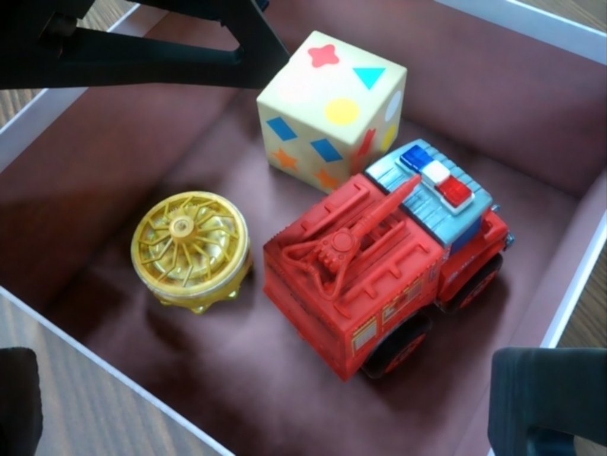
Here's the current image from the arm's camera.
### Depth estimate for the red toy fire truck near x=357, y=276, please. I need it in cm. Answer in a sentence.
In camera coordinates, the red toy fire truck near x=357, y=276 has a depth of 19.0 cm.

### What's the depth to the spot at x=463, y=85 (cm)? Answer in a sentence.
The distance from the camera to the spot at x=463, y=85 is 26.3 cm.

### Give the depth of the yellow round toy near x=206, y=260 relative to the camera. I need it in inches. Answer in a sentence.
Looking through the camera, the yellow round toy near x=206, y=260 is about 9.6 in away.

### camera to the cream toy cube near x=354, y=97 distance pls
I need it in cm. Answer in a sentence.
From where the picture was taken, the cream toy cube near x=354, y=97 is about 25.0 cm away.

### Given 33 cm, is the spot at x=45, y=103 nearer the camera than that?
yes

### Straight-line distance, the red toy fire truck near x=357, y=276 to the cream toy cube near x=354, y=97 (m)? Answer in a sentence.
The vector from the red toy fire truck near x=357, y=276 to the cream toy cube near x=354, y=97 has a length of 0.094 m.

